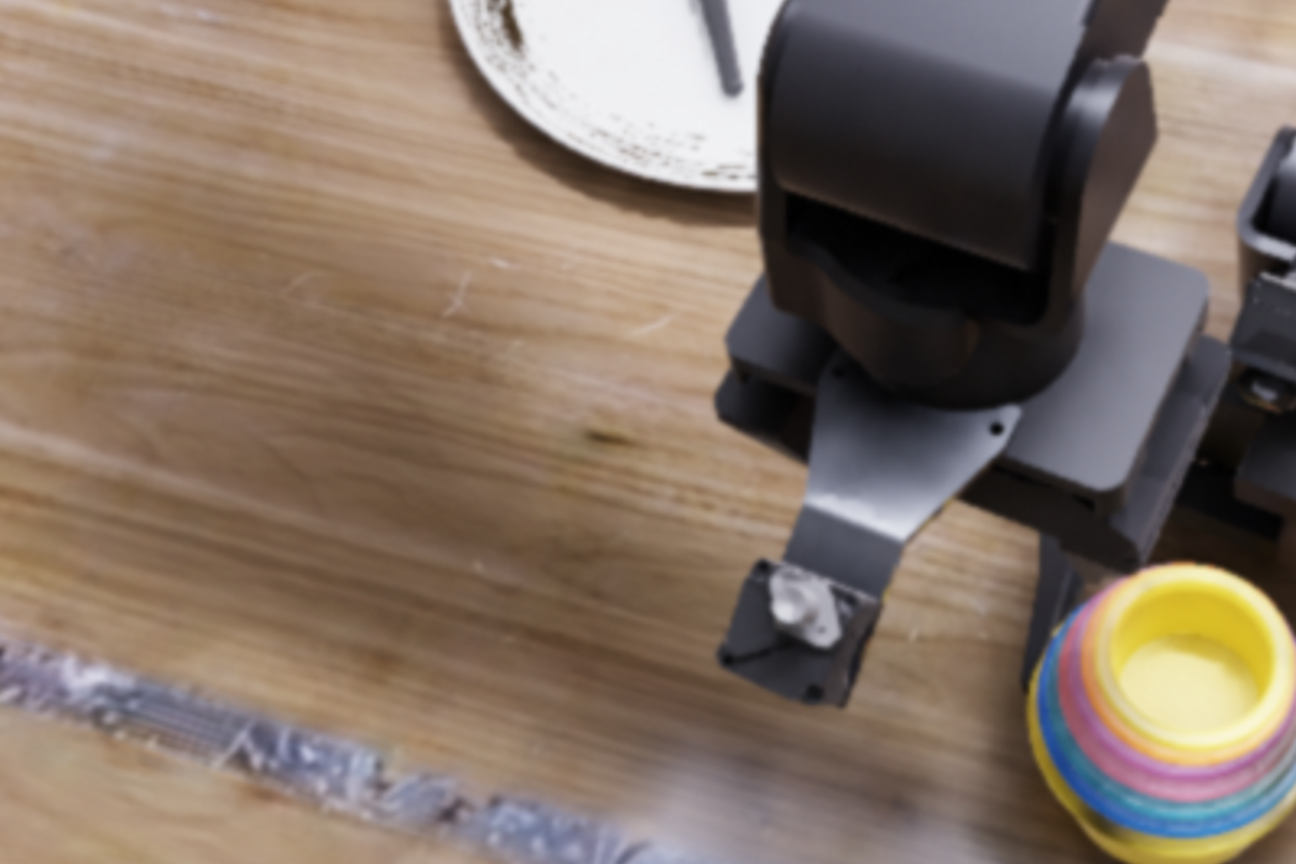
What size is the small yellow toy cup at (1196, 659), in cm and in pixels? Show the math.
Actual size ≈ 5.4 cm
Edges: (1095, 659), (1291, 659)
Apparent size = 1291 − 1095 = 196 px
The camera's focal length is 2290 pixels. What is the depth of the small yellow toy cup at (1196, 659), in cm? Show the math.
Distance = focal length × actual size / apparent size = 2290 × 5.4 / 196 = 63.1 cm
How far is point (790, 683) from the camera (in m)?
0.484
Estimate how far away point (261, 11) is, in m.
0.909
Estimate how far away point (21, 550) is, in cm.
76.8
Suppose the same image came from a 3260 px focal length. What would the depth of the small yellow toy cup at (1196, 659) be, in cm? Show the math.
Distance = focal length × actual size / apparent size = 3260 × 5.4 / 196 = 89.8 cm
